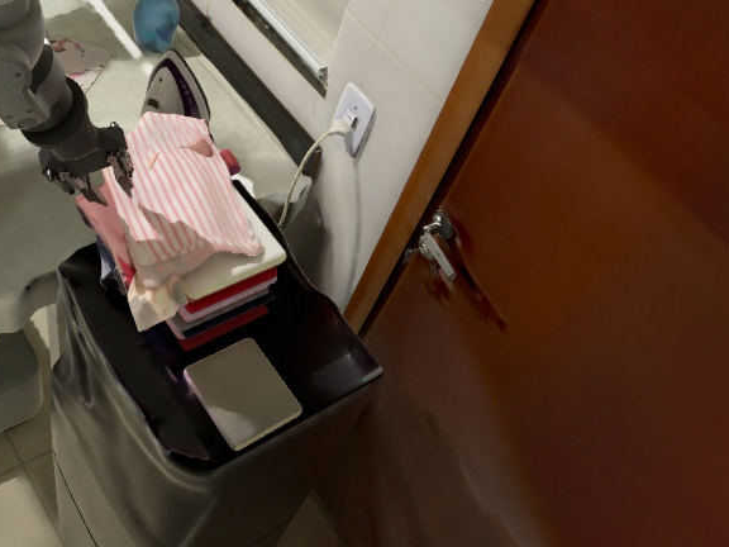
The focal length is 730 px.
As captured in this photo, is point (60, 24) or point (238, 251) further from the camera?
point (60, 24)

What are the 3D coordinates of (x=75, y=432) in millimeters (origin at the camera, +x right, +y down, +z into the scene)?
(-456, 250, 1123)

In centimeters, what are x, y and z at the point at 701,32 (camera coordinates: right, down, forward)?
(35.8, -25.6, 79.1)

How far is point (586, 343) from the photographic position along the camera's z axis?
41.90 inches

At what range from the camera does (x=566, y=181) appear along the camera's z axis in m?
0.989

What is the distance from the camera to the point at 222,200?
2.996ft

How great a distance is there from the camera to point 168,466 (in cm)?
85.7

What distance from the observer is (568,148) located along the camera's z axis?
0.967m

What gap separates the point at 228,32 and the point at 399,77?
500 mm

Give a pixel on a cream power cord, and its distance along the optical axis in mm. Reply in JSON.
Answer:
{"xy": [343, 131], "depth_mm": 1262}

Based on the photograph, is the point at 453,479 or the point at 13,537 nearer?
the point at 453,479

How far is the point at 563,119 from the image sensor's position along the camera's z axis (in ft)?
3.140

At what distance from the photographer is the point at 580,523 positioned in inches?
47.74

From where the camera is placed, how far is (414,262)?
129.4 centimetres

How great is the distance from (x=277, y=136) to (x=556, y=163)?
0.637 metres

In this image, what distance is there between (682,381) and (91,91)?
3.758 ft

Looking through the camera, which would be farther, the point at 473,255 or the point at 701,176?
the point at 473,255

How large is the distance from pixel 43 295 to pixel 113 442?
0.306m
